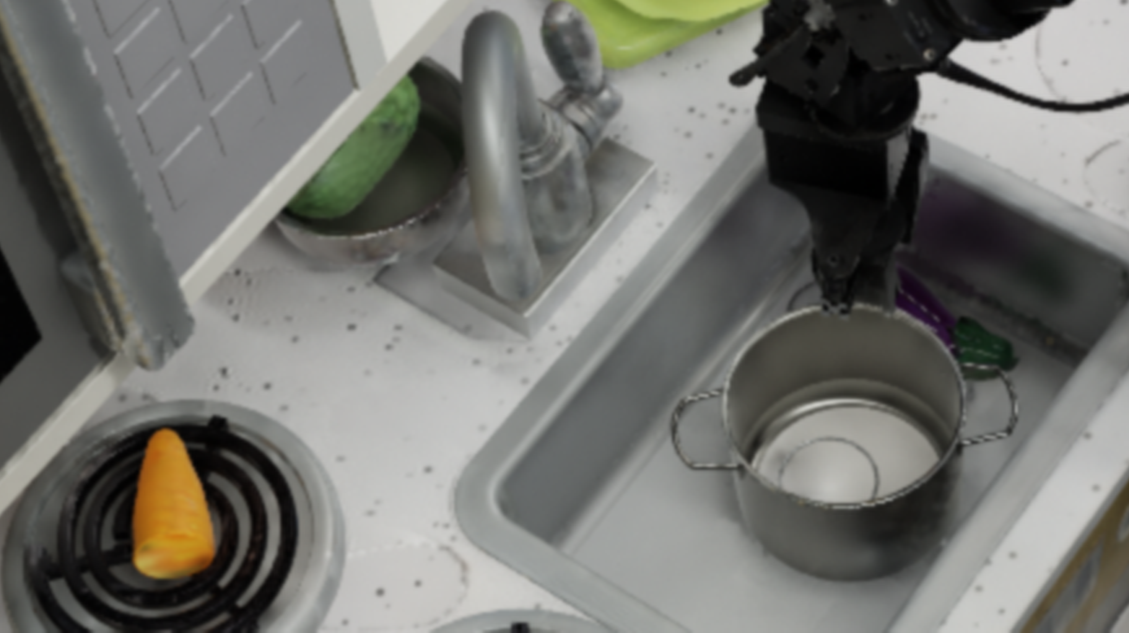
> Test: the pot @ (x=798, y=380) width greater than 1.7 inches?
yes
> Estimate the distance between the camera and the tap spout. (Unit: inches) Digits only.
42
